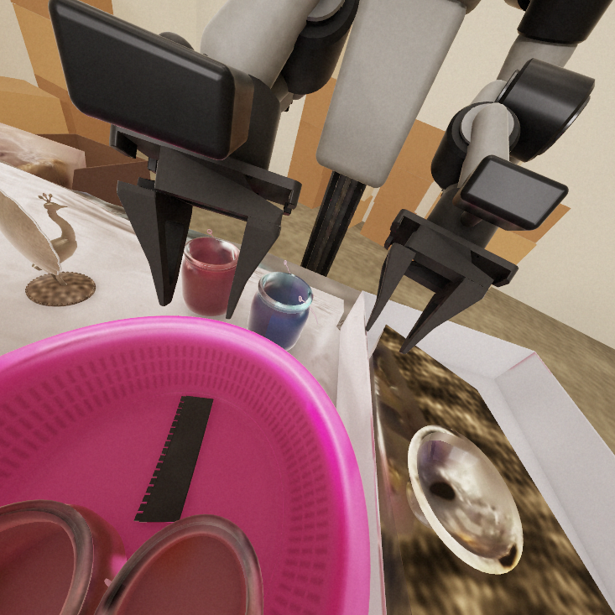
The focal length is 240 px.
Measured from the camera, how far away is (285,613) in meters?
0.169

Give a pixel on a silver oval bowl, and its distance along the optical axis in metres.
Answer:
[476,535], 0.171 metres

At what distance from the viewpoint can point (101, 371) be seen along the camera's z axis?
228mm

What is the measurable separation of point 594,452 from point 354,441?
1.093ft

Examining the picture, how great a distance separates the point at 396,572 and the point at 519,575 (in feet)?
0.335

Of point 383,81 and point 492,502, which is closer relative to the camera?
point 492,502

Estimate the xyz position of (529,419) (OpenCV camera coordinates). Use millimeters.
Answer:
(365, 185, 391)

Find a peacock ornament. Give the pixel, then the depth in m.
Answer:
(74,287), 0.334 m

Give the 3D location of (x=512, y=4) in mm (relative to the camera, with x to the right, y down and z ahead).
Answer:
(323, -476, 373)

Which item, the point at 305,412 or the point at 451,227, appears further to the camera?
the point at 305,412

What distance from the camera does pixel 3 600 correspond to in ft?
0.506

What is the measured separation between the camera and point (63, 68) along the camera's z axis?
0.201 feet

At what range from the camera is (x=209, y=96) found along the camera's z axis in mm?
64

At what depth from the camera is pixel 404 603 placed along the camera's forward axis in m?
0.163

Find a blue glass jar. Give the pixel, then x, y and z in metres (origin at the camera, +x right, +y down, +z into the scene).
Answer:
(279, 317), at (-0.035, 0.014, 0.312)

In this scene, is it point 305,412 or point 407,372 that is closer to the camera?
point 305,412

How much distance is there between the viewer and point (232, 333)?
25.8cm

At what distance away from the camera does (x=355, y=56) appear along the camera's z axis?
42.2 centimetres

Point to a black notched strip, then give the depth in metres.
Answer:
(171, 506), 0.206 metres

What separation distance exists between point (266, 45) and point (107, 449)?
33.0 centimetres

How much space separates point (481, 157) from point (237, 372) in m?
0.305
